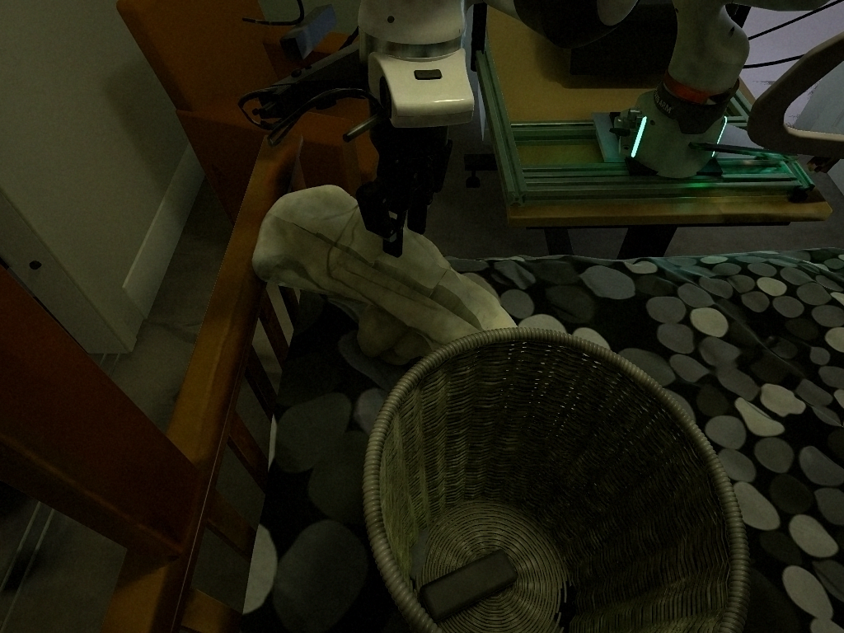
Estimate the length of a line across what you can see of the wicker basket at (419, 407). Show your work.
Physical size: about 27.6 cm
Edge pixels: (363, 480), (730, 480)
Apparent size = 730 - 363 = 367 px
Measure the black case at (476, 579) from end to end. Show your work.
Physical size: about 10.3 cm
Edge pixels: (425, 605), (510, 563)
Apparent size = sqrt((510 - 425)^2 + (605 - 563)^2) = 95 px
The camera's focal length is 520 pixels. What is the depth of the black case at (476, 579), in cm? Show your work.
Distance from the camera = focal length * physical size / apparent size = 520 * 10.3 / 95 = 56.4 cm
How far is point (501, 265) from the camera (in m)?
0.876
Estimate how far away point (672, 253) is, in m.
1.953
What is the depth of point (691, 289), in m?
0.835
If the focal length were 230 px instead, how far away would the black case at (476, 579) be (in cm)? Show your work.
Distance from the camera = focal length * physical size / apparent size = 230 * 10.3 / 95 = 24.9 cm
